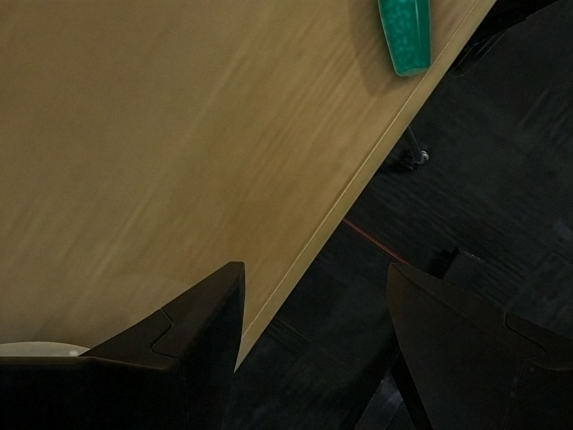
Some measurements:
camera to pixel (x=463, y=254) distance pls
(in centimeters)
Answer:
94
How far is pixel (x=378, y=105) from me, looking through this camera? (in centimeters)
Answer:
20
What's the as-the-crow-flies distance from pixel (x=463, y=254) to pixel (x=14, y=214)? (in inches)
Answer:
37
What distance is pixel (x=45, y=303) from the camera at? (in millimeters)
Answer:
218
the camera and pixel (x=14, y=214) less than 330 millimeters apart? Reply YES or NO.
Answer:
YES
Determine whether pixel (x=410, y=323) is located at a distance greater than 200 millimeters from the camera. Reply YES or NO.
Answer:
NO
